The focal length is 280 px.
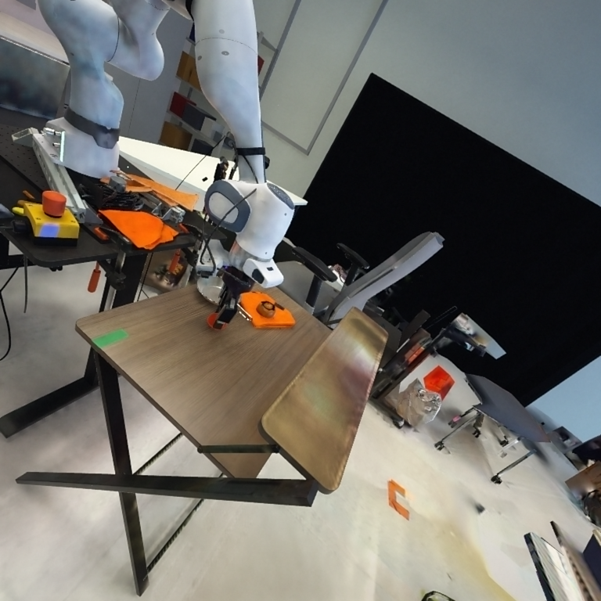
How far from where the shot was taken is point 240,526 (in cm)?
103.6

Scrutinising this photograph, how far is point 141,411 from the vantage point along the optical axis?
1166 millimetres

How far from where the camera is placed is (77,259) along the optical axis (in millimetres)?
616

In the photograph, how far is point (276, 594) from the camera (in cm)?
94.2

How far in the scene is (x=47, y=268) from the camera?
146.4 centimetres

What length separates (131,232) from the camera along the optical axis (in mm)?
745

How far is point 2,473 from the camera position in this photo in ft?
2.76

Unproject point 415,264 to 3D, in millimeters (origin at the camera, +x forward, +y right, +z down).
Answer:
(1265, 514, -159)

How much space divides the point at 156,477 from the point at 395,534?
1.30 meters

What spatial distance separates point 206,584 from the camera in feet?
2.88

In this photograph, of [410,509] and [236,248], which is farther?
[410,509]

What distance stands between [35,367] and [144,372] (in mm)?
928

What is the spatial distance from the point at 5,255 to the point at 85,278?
0.34m

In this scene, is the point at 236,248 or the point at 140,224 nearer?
the point at 236,248

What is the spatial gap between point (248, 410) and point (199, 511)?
715 mm

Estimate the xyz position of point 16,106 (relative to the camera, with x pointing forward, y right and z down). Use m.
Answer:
(1.001, -1.003, -0.683)

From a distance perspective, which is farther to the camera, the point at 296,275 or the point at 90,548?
the point at 296,275
